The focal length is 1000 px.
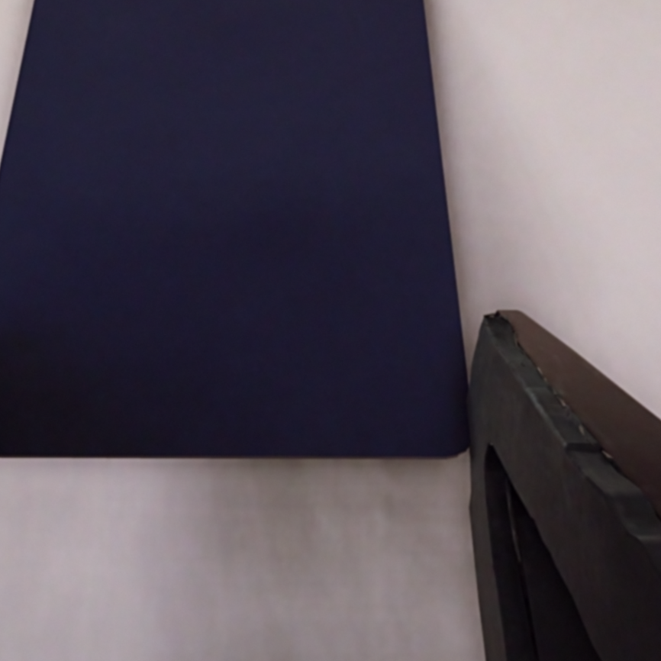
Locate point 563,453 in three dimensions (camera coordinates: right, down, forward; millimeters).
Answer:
(16, 8, 71)

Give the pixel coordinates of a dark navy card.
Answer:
(208, 185)

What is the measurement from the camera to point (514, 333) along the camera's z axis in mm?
93

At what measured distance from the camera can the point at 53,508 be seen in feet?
0.454

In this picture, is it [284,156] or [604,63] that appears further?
[604,63]

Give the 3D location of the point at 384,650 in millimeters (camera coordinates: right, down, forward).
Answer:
(7, 43, 137)

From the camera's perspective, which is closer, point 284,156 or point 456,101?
point 284,156

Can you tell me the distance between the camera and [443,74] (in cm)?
14.6

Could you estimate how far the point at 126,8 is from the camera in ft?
0.442

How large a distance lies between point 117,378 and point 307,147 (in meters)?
0.038

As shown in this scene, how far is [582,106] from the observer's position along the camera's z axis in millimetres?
146

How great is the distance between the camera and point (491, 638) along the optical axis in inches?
3.75

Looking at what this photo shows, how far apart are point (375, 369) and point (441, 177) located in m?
0.028

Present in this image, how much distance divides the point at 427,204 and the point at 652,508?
6.3 cm

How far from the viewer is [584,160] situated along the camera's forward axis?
5.71 inches

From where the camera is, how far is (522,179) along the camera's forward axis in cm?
14.5

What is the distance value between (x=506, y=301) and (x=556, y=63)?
3.6 cm
